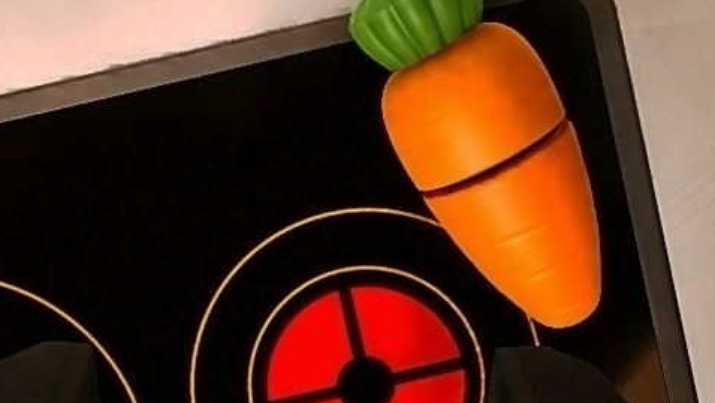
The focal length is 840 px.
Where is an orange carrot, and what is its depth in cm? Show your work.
Position in the image: (549, 250)
Edge pixels: (477, 269), (595, 208)
Size in the image = √((595 - 477)² + (269 - 208)²) = 133 px
Real size ≈ 2.9 cm
Depth = focal length · real size / size in the image = 840 · 2.9 / 133 = 18.3 cm
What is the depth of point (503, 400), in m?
0.102
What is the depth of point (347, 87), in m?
0.212
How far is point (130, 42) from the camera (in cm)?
21.5
